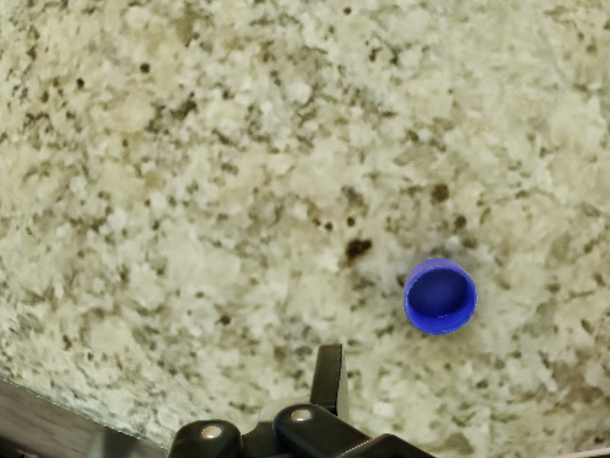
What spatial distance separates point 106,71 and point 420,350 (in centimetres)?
18.5

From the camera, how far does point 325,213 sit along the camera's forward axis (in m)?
0.223

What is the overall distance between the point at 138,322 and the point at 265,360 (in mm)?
62

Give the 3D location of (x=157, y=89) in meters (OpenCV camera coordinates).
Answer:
(-0.064, -0.059, 0.221)

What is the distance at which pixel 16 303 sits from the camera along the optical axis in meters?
0.250

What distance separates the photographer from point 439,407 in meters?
0.235

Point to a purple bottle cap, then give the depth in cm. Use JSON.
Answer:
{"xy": [435, 312], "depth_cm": 22.5}

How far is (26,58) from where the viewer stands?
0.225m

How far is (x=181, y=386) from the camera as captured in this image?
0.248 metres

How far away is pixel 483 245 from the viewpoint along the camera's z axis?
0.218 metres

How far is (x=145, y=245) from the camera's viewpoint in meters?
0.235

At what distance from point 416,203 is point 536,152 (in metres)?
0.055

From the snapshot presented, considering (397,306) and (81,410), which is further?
(81,410)

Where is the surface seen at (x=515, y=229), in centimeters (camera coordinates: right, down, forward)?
(8.8, 0.0, 21.5)

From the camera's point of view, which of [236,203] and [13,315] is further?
[13,315]

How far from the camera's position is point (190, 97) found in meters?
0.220

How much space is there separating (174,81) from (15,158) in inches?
3.54
